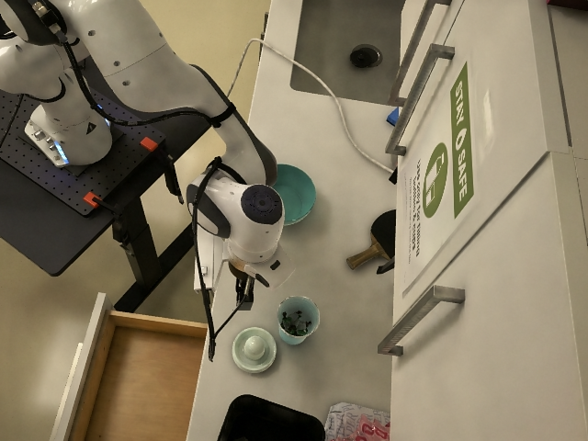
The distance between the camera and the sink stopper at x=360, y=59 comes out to 1.9m.
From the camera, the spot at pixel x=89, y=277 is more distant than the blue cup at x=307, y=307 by 1.0m.
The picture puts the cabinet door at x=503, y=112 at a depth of 0.5m.
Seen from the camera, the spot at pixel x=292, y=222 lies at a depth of 1.4m.
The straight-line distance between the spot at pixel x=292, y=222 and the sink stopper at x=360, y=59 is 0.8m.
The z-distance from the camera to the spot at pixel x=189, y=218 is 2.4m.
